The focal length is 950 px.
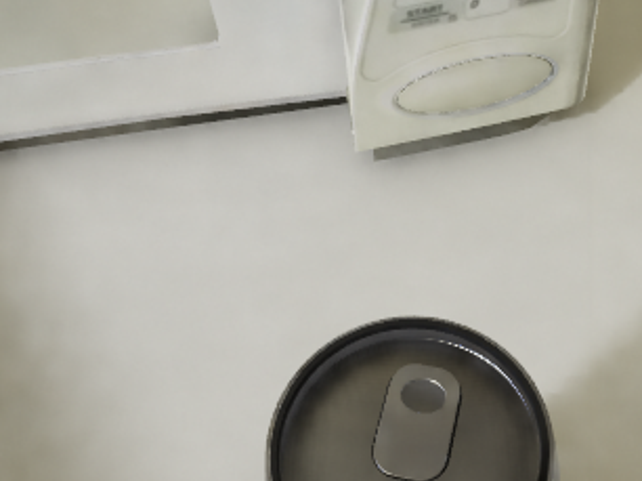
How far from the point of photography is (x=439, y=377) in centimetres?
18.7

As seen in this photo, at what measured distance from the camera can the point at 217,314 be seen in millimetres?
375

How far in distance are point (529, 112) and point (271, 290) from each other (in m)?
0.13

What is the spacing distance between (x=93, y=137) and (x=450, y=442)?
29.0 cm

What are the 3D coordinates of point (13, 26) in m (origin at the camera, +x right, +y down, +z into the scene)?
(-0.123, -0.087, 0.400)

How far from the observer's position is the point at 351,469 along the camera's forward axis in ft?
0.59

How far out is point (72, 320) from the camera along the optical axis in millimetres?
382

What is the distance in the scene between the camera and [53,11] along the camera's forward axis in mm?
402

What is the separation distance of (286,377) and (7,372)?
103 millimetres

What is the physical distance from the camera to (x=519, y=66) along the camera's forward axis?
0.36 metres

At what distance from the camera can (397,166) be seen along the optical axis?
1.323 feet

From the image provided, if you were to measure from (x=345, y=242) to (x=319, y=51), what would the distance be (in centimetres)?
7.9

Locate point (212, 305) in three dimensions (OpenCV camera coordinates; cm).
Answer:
(-4.1, 2.5, 37.8)

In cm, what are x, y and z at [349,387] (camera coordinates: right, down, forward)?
(0.6, 2.9, 19.0)

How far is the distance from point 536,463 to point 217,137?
0.28 m

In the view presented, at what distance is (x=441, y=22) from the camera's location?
335 millimetres

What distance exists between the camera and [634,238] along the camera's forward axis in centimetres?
36.9
